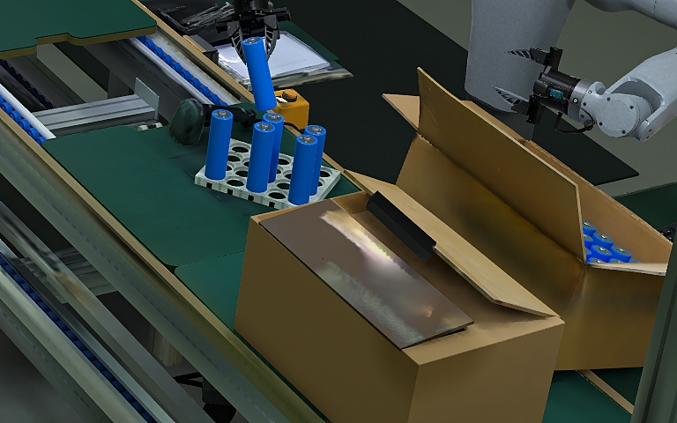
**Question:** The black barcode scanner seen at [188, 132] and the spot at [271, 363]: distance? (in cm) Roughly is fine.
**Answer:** 75 cm

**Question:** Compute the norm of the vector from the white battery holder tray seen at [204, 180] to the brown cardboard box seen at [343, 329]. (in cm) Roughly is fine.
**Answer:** 77 cm

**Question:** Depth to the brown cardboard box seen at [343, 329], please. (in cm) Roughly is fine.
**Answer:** 358 cm

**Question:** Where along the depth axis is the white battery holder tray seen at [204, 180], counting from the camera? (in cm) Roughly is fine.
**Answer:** 426 cm

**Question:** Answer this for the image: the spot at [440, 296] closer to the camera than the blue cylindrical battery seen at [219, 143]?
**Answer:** Yes

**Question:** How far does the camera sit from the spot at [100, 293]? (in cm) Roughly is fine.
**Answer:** 493 cm

